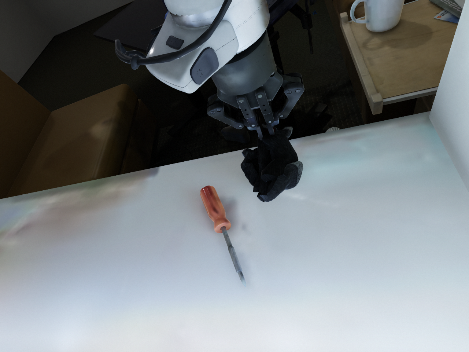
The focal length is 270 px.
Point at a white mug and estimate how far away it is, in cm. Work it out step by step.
Position in the image: (386, 15)
Endpoints: (350, 16), (400, 16)
Span in the image = 400 - 350 = 50 px
Physical span ≈ 12.2 cm
Distance from the camera = focal length · physical span / span in the image = 270 · 12.2 / 50 = 65.9 cm
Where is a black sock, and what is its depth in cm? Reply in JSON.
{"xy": [270, 169], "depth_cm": 38.7}
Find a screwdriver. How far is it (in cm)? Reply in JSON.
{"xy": [217, 215], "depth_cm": 44.4}
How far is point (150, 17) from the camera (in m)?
1.214
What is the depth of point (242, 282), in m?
0.379
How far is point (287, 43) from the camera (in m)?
2.042
